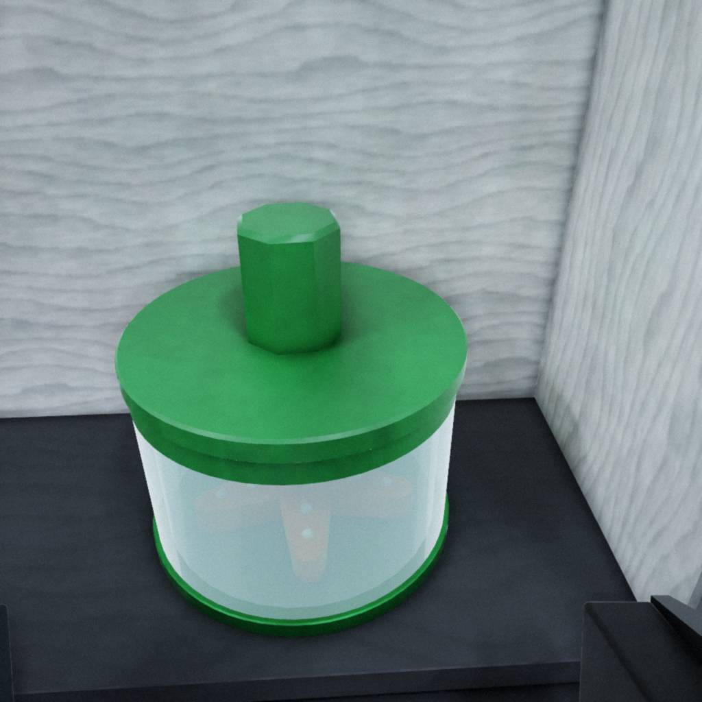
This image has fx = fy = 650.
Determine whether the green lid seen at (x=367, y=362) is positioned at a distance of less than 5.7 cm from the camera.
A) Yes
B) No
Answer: B
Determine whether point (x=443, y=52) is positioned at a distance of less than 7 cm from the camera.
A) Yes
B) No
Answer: B
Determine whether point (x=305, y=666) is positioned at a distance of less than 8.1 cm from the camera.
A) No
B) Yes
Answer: A
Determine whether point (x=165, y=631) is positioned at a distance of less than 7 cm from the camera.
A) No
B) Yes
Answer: A
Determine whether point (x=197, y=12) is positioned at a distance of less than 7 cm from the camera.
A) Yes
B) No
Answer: B
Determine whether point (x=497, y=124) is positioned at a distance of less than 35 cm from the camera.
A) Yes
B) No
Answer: A
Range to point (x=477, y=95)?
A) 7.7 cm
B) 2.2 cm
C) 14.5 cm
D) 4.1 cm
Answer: C
